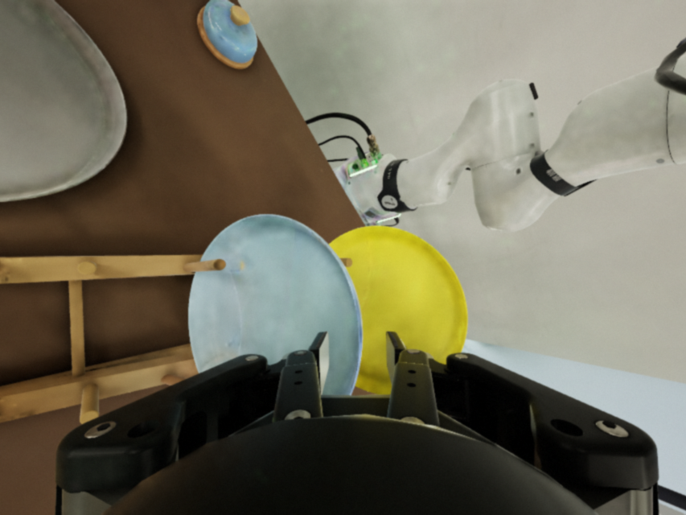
How far does the wooden plate rack at (44, 397) lie from the point of view of this shot?
(A) 197 mm (B) 721 mm (C) 304 mm (D) 468 mm
(A)
Camera-wise, pixel (419, 406) or pixel (677, 298), which is closer?
(A) pixel (677, 298) (B) pixel (419, 406)
(B)
Estimate the distance from the camera to pixel (518, 73).
(A) 379 mm (B) 596 mm
(B)
